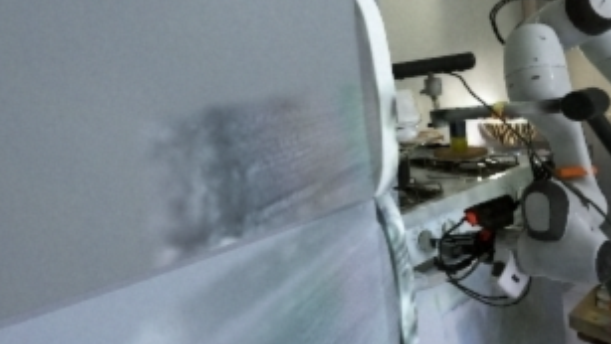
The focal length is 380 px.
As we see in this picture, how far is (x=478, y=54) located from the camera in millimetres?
2328

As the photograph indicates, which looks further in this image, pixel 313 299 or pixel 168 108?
pixel 313 299

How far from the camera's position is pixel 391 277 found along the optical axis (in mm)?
862

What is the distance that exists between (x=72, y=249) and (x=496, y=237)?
2.464 ft

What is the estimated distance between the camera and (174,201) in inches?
22.99

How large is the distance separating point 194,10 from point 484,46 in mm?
2291

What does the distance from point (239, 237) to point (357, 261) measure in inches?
10.49

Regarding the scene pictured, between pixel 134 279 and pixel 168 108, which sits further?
pixel 134 279

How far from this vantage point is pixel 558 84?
2.380 ft

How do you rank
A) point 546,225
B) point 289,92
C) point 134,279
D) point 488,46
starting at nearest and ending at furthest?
point 134,279 → point 289,92 → point 546,225 → point 488,46

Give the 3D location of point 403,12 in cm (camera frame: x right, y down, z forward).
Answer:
(51.1, -86.7, 193.5)

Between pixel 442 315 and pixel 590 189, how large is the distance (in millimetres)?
499

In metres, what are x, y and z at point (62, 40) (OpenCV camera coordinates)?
(-0.322, -0.178, 0.469)

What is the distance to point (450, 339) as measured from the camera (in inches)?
43.85

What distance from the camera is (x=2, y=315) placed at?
50.2cm

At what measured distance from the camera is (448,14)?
2134 millimetres

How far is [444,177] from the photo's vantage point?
126.6 centimetres
